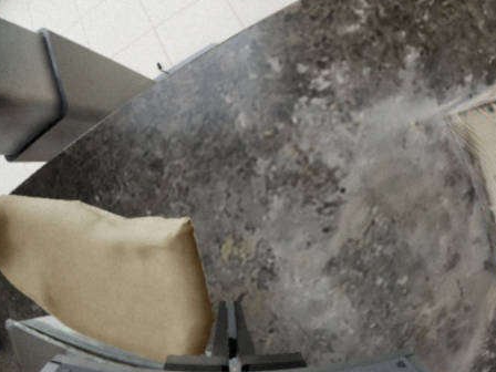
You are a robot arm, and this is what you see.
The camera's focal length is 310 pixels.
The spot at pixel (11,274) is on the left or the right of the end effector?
Left

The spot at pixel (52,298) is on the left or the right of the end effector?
Left

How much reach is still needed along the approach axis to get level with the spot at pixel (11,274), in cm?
3.6 cm

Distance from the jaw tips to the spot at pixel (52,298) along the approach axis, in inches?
0.4 in

